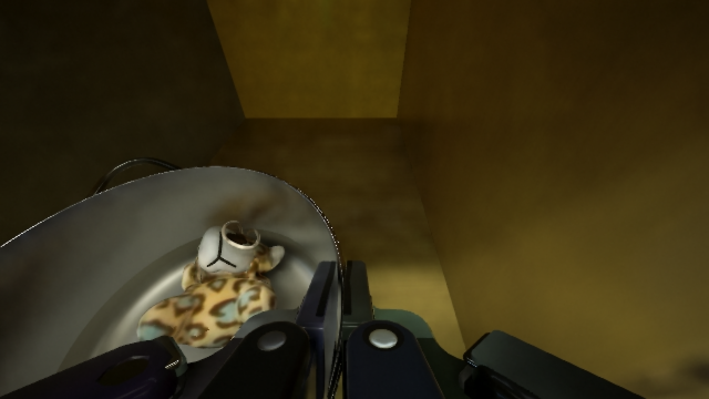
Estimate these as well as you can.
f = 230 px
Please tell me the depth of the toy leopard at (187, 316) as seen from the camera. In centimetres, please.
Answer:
9.5 cm
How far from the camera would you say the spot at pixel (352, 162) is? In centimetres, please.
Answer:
29.7 cm
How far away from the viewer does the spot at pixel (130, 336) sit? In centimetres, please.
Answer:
11.8 cm
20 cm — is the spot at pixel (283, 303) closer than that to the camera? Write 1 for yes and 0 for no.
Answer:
1
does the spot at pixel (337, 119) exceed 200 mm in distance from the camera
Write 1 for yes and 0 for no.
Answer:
1
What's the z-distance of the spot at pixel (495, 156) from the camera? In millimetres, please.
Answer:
116 mm
